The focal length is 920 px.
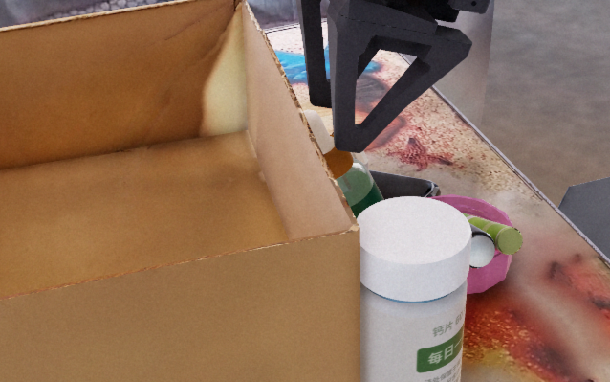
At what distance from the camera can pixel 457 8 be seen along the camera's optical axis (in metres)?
0.414

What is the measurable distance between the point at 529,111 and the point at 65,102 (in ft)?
3.652

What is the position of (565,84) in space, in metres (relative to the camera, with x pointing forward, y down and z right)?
(1.672, -0.187, 0.461)

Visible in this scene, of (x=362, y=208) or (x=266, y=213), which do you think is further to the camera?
(x=266, y=213)

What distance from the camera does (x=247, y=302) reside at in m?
0.394

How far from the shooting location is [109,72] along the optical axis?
2.060ft

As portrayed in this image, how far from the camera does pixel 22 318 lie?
0.370 m

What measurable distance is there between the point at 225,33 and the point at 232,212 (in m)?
0.129

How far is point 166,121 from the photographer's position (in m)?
0.659

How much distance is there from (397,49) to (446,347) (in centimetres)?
13.8

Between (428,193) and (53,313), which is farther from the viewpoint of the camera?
(428,193)

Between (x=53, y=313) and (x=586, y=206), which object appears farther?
(x=586, y=206)

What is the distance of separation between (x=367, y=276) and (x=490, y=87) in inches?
52.56

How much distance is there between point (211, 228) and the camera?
0.577 metres

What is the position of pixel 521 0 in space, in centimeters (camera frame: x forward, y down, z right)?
(199.6, -40.2, 45.7)

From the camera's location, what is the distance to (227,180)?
0.622 meters

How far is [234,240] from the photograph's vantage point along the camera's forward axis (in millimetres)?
565
